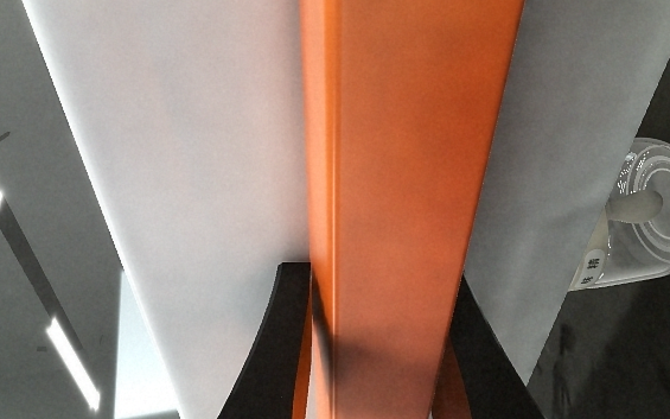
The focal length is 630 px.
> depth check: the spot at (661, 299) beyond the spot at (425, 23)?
yes
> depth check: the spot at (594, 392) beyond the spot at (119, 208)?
yes
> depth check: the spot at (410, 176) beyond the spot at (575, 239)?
no
